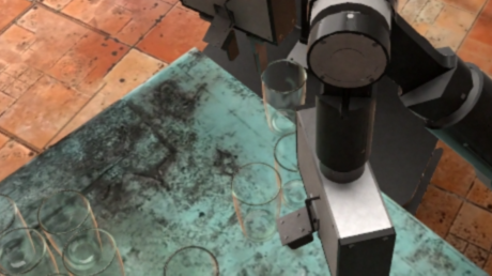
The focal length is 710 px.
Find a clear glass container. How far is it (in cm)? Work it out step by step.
Pixel: (62, 215)
Edge pixels: (44, 233), (87, 200)
Span in the image = sqrt((87 - 44)**2 + (233 - 200)**2) = 54 px
Physical span ~ 6.4 cm
Distance from the camera = focal length * physical span / span in the image = 710 * 6.4 / 54 = 84.1 cm
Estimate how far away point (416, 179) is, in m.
1.298
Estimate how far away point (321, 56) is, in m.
0.474
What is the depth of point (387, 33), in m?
0.473
